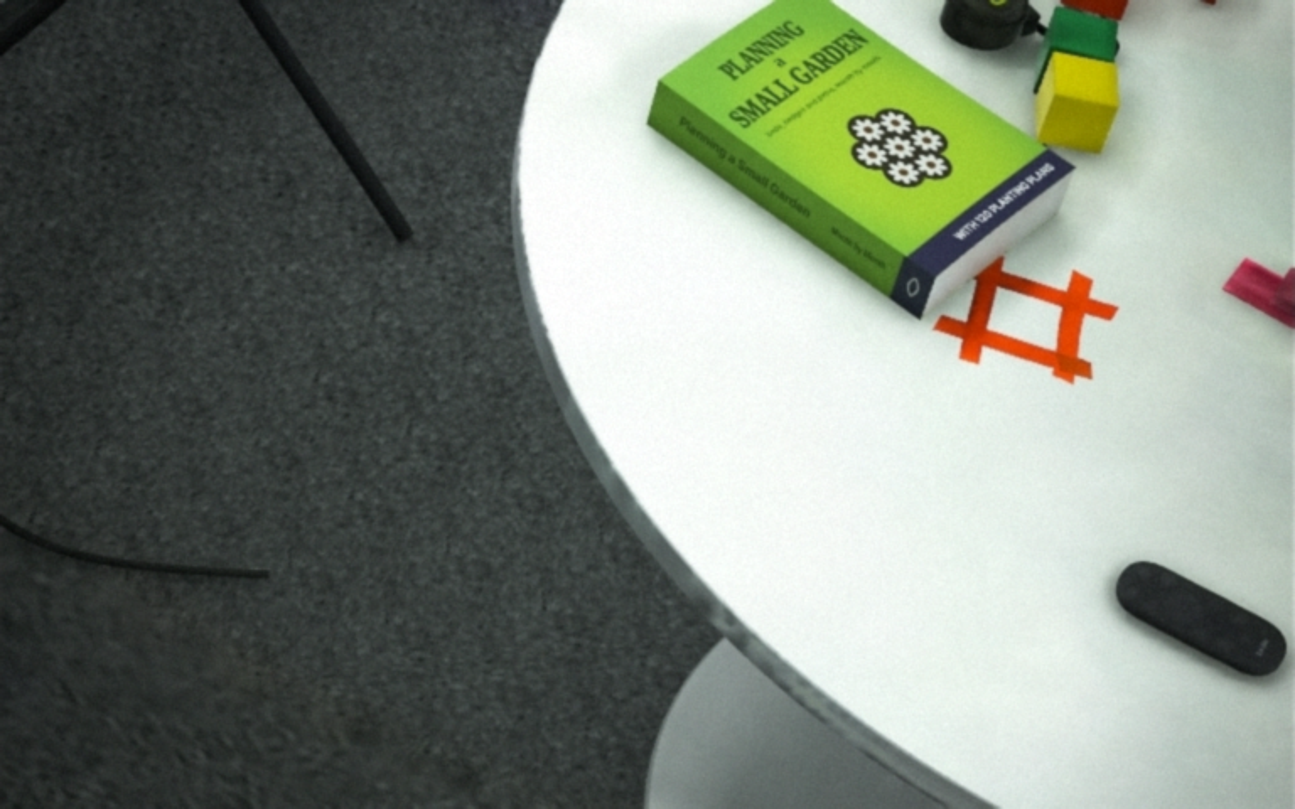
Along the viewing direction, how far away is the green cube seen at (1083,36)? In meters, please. around 2.84 metres
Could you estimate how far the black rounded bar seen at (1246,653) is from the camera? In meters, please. around 2.49 metres
